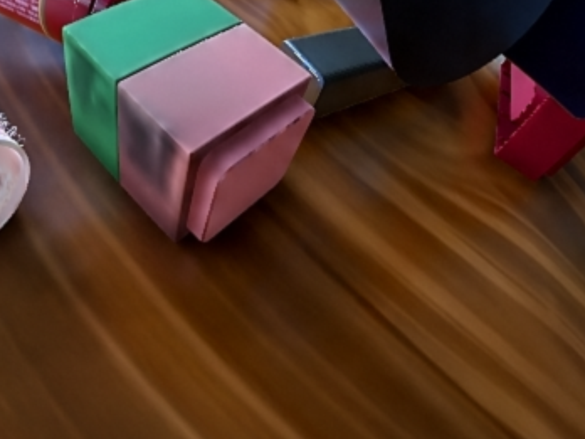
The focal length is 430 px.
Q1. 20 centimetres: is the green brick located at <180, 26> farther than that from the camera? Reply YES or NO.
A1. NO

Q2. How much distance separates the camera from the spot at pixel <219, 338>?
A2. 8.3 centimetres

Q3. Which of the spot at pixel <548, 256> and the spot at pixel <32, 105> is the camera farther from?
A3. the spot at pixel <548, 256>

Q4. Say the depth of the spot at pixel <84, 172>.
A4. 9.0 centimetres

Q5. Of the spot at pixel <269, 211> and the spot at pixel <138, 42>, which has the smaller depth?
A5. the spot at pixel <138, 42>

